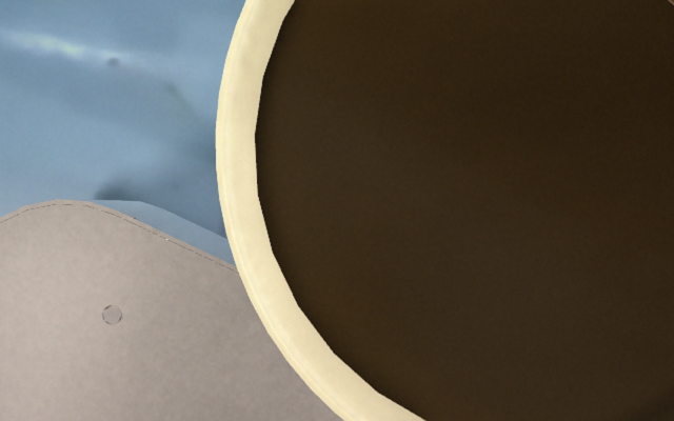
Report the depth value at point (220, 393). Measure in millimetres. 721 millimetres
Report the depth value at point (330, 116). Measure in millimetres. 285 millimetres
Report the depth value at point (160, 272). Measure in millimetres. 719 millimetres
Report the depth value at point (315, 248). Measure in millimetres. 286 millimetres
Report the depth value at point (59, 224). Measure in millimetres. 716 millimetres
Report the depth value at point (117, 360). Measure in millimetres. 718 millimetres
